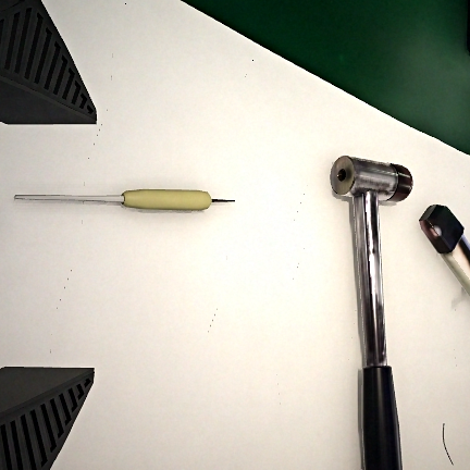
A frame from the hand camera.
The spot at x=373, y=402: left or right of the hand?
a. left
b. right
b
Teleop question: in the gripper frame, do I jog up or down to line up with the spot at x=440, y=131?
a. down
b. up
b
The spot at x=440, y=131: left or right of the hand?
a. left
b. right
b
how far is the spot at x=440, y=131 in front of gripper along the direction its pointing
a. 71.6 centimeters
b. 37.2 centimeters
b
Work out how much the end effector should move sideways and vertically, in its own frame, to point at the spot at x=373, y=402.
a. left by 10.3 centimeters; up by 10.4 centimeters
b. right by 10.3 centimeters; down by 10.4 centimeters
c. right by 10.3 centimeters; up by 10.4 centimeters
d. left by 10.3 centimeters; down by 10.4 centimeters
b
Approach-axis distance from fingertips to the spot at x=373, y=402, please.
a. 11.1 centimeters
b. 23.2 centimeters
b
